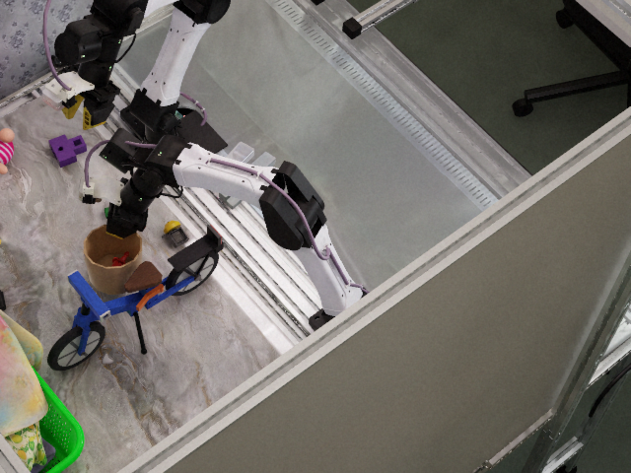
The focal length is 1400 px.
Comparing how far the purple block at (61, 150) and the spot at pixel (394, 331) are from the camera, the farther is the purple block at (61, 150).
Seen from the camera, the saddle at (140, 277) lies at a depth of 2.52m.
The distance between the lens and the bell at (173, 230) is 2.73m.
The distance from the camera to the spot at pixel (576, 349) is 2.39m.
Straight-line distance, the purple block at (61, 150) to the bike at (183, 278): 0.42m.
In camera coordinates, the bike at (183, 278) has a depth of 2.62m.
